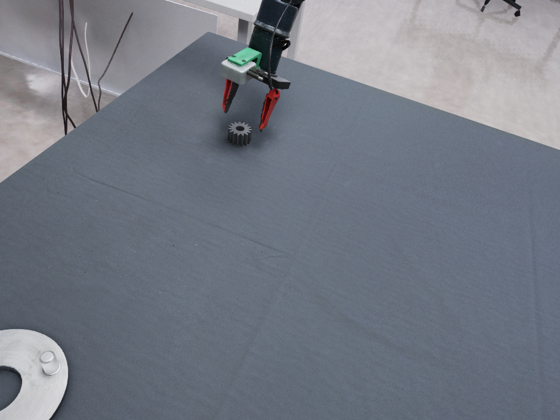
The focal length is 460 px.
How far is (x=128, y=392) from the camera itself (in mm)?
515

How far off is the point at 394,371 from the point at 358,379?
0.05 m

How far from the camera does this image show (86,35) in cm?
160.1

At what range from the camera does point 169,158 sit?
78.8 cm

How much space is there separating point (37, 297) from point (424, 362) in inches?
19.14

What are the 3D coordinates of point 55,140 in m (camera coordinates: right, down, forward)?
(-1.006, -0.316, 2.117)

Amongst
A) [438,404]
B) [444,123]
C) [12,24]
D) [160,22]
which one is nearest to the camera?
[438,404]

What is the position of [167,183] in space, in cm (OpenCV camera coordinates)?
(-17.9, -4.3, 74.4)

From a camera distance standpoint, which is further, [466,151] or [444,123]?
[444,123]

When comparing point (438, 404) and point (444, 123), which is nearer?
point (438, 404)

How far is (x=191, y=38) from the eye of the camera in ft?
4.73

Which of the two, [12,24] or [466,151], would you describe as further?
[12,24]

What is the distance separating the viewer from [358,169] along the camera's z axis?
2.738 ft

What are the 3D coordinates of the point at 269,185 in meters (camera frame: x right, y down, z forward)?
(-0.016, -0.041, 0.772)

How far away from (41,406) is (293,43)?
2.12m

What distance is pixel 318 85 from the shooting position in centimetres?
102.6

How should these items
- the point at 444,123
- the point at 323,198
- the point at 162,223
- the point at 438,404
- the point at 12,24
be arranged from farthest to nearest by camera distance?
the point at 12,24 → the point at 444,123 → the point at 323,198 → the point at 162,223 → the point at 438,404

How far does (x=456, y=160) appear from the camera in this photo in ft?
2.94

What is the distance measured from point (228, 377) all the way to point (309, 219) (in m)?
0.28

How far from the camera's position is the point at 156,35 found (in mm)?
1484

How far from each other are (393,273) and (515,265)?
0.699 ft

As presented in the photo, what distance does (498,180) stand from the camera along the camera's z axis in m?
0.87

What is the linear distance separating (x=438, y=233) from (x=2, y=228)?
2.115 ft
